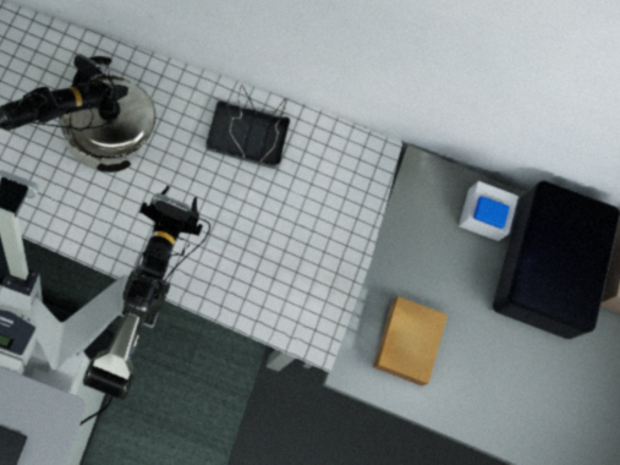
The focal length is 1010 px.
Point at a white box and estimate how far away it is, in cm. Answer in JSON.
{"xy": [490, 233], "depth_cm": 257.8}
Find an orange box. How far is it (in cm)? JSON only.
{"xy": [406, 354], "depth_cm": 244.0}
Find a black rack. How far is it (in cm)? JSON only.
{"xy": [229, 120], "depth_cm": 265.6}
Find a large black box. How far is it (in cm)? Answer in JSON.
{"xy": [549, 266], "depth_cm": 245.1}
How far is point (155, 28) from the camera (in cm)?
258.0
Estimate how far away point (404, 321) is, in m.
2.467
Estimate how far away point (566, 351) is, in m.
2.530
